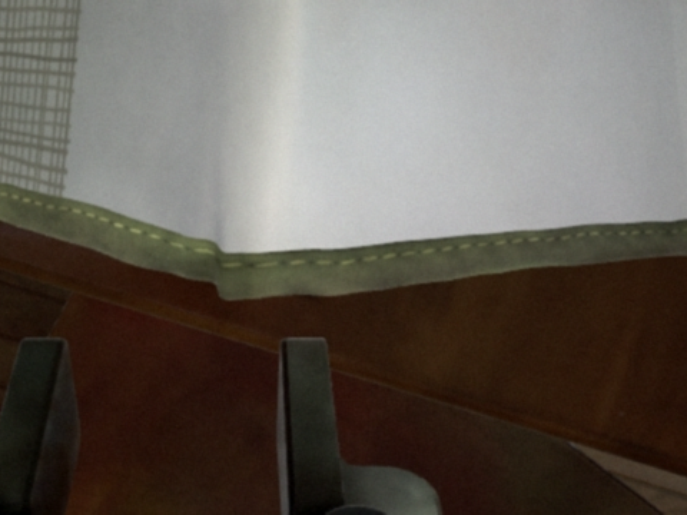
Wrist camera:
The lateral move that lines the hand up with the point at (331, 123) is 3.1 cm right.
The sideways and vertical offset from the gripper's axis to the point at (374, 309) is 6.6 cm right and 13.3 cm down.
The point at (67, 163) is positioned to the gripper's left.
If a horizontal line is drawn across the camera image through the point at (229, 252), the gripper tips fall below it.
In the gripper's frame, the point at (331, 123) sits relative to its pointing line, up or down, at 0.6 cm up.
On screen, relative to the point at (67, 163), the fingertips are lower.
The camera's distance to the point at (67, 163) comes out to 28.3 cm.
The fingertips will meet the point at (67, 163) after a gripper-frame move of 3.6 cm left, 2.0 cm down and 12.3 cm forward.
